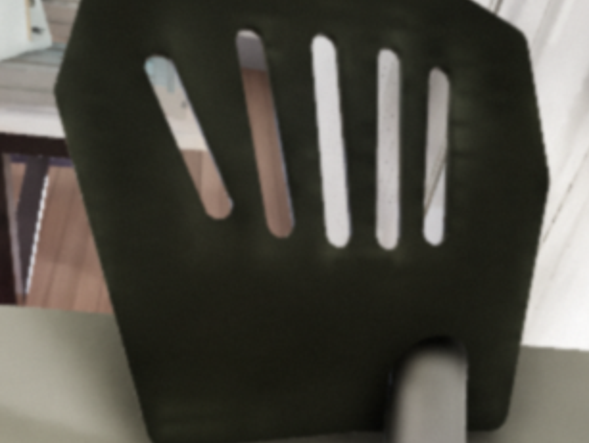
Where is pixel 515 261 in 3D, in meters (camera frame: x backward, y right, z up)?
(-0.131, 0.042, -0.008)

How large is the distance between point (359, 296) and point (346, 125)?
0.030 metres

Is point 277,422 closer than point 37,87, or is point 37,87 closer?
point 277,422

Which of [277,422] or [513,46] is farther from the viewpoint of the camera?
[513,46]

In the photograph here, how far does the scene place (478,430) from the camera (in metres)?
0.124

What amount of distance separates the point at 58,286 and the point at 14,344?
166.7 centimetres

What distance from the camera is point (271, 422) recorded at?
0.114 metres

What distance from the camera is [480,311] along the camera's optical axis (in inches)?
5.03

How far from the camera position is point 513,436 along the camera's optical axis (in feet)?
0.420

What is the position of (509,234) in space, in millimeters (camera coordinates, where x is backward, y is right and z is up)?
(-132, 41, -3)

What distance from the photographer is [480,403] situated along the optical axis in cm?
12.5

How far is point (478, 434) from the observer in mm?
127

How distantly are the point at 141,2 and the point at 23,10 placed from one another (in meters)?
0.748

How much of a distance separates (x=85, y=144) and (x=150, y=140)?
0.010 meters

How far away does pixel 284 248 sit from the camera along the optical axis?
0.119 m

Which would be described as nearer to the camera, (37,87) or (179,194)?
(179,194)

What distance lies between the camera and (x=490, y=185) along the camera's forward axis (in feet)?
0.434
